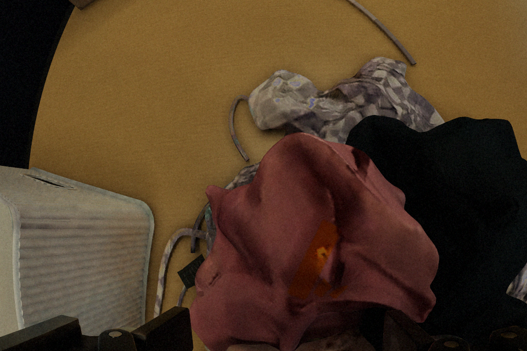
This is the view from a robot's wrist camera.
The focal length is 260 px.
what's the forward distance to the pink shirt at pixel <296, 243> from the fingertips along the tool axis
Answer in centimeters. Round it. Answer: 2 cm.
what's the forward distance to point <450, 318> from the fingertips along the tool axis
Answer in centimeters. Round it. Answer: 3 cm.
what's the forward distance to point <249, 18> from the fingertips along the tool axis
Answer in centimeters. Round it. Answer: 12 cm.
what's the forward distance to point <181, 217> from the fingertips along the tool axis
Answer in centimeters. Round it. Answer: 12 cm.
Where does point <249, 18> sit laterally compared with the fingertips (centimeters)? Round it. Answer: 6 cm left.
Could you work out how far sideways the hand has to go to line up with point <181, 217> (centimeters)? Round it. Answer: 12 cm left.
